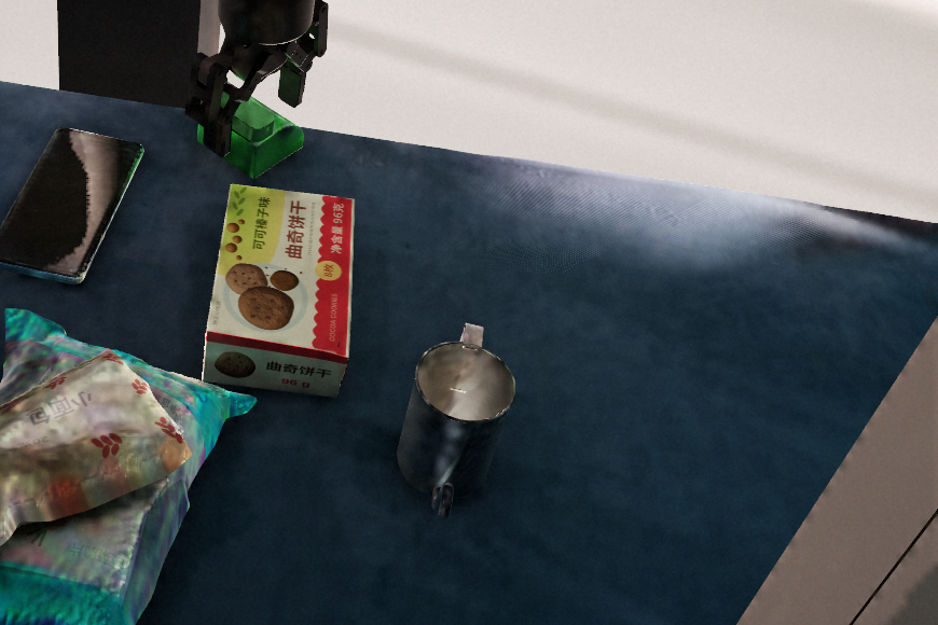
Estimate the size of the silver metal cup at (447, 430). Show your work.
Real size: about 11.1 cm
Opposite edges: (424, 494), (482, 335)
Apparent size = sqrt((482 - 424)^2 + (494 - 335)^2) = 169 px
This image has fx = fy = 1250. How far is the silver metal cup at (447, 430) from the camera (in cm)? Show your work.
Distance = focal length * real size / apparent size = 1250 * 11.1 / 169 = 82.1 cm
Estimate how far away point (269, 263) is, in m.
0.894
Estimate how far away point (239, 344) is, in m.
0.843
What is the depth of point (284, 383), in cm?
86.8
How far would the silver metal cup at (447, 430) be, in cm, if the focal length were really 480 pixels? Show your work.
Distance = focal length * real size / apparent size = 480 * 11.1 / 169 = 31.5 cm
